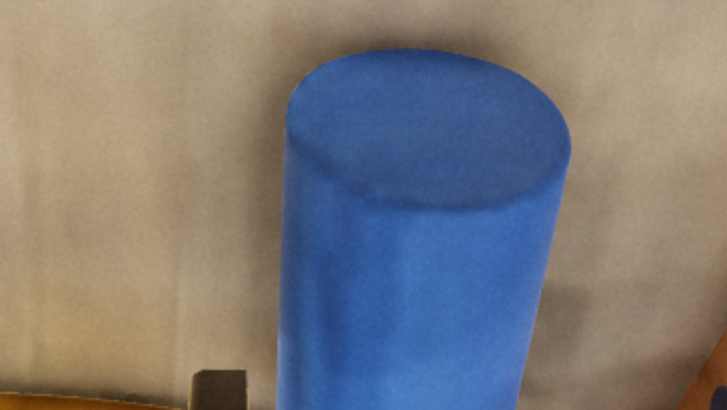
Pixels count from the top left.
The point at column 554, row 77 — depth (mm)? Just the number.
193

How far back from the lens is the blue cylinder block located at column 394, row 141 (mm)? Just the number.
168

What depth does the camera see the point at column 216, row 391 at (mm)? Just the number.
145

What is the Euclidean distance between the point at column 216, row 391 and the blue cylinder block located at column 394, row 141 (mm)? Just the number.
44

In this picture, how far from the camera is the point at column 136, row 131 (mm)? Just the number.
193

